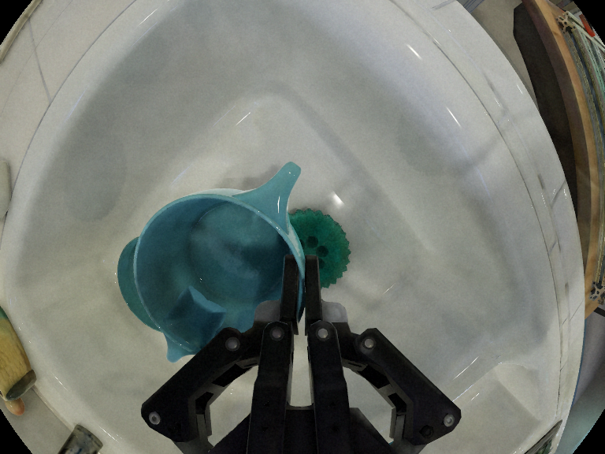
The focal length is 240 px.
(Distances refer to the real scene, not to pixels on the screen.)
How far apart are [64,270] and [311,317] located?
33.9 cm

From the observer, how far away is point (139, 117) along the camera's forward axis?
165 millimetres

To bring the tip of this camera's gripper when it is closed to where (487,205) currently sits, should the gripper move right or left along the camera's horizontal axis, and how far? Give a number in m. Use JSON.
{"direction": "right", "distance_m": 0.112}

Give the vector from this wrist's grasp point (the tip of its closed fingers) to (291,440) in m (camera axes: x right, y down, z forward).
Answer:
(-0.003, 0.054, -0.070)

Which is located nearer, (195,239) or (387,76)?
(387,76)

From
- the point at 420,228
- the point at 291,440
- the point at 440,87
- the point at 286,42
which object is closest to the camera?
the point at 291,440

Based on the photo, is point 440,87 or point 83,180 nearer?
point 440,87

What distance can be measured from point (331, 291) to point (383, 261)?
8.2 cm

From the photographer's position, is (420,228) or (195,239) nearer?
(195,239)

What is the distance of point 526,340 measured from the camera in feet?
0.448

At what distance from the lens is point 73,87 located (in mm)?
93

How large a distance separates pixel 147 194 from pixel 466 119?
348 millimetres

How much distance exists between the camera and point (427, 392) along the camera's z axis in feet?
0.229

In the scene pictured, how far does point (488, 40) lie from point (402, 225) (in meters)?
0.225

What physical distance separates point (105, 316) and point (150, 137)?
0.876ft

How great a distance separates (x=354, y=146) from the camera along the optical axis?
0.239m

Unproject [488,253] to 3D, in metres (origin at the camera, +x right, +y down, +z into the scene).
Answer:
(0.133, 0.019, 0.137)

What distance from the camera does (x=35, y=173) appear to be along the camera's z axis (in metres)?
0.102

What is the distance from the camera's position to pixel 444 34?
3.73 inches

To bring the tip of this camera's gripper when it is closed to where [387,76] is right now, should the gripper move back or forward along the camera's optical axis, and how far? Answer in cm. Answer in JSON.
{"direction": "back", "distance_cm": 2.3}

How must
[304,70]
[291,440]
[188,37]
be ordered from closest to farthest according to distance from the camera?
[291,440]
[188,37]
[304,70]

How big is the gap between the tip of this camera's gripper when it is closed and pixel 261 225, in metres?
0.055

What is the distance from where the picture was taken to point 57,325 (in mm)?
176

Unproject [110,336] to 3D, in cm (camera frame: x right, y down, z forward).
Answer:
(-27.2, 15.6, 24.4)

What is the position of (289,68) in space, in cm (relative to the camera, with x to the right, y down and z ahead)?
(-1.3, -15.3, 20.0)

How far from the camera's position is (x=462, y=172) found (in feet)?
0.383

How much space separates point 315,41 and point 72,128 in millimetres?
182
